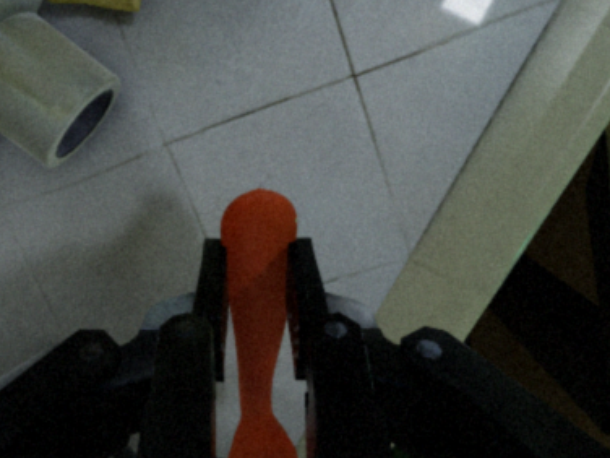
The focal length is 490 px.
Check whether the spot at (x=86, y=86) lies at a greater depth than the spot at (x=367, y=403).
A. Yes
B. No
A

Is the spot at (x=174, y=140) further away from the camera than the spot at (x=30, y=62)?
A. No
B. Yes
B

In this image, which is closer: the spot at (x=265, y=423) or the spot at (x=594, y=335)?
A. the spot at (x=265, y=423)
B. the spot at (x=594, y=335)
A

Compute the depth of the spot at (x=135, y=385) in camera coordinates.
A. 6.7 cm
B. 4.5 cm
C. 9.9 cm
C

Based on this photo, what's the distance between the spot at (x=174, y=140) and the spot at (x=265, y=423)?
A. 34.2 cm
B. 163.4 cm
C. 15.7 cm
D. 74.8 cm
C

